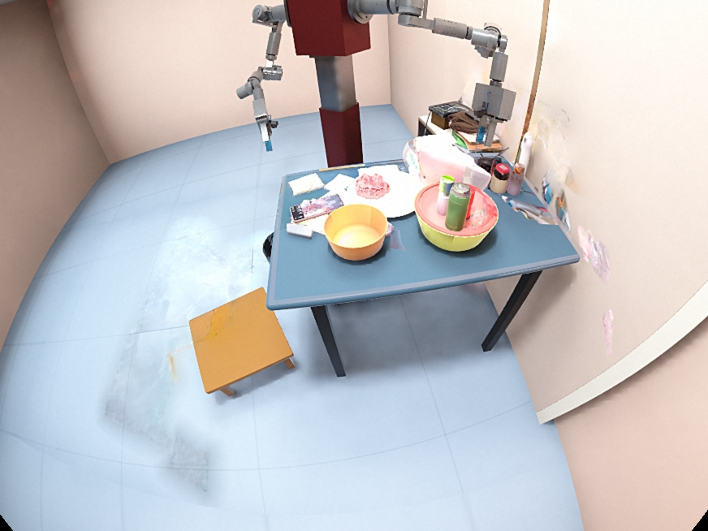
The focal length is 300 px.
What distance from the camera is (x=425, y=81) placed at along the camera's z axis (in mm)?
2020

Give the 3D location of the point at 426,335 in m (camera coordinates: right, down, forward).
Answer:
(0.351, 0.343, 1.423)

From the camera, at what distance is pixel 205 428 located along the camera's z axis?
117.3 cm

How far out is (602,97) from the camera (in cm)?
53.1

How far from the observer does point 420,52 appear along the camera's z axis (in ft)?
6.288

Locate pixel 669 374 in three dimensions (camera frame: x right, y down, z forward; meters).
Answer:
(0.862, 0.318, 0.472)

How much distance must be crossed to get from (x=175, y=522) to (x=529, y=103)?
2254mm

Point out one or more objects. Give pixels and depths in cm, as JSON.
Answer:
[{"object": "smartphone", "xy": [312, 212], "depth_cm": 92.2}, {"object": "yellow basin", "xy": [463, 243], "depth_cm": 73.8}, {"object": "wooden stool", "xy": [228, 352], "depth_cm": 120.7}, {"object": "round container", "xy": [426, 204], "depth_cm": 83.0}, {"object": "green can", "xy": [458, 200], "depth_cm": 69.2}, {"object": "orange bowl", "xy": [364, 227], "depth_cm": 86.8}]

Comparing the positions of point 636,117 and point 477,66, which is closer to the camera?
point 636,117

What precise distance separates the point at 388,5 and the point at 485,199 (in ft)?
2.388

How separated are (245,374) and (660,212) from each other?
4.806ft

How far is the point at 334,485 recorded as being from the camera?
1.010 m

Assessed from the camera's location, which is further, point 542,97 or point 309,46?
point 309,46

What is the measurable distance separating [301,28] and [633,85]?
3.741ft

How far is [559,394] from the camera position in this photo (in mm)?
930

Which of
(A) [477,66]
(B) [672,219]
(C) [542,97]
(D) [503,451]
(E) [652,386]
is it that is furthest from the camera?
(A) [477,66]

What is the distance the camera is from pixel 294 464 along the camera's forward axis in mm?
1076

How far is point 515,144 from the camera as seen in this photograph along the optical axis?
3.741 ft
